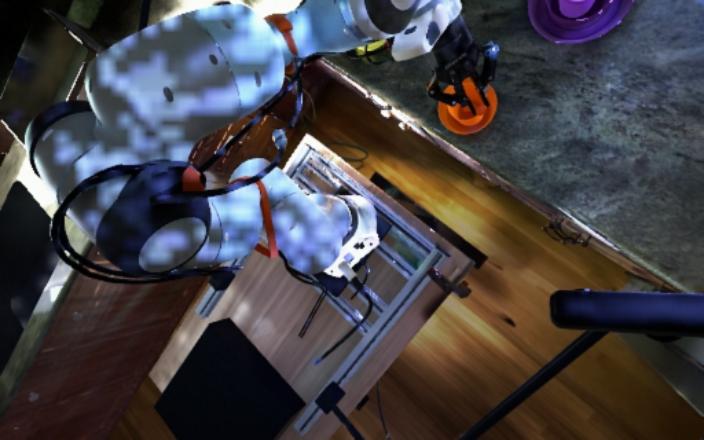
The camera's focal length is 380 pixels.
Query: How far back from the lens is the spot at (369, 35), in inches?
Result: 20.1
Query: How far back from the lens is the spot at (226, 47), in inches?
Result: 13.8
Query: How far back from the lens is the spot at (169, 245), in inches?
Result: 13.8
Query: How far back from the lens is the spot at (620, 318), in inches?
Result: 12.4
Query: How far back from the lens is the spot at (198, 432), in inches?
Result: 44.5
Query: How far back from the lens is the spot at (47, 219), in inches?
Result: 67.4
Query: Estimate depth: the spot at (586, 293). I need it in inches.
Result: 13.1
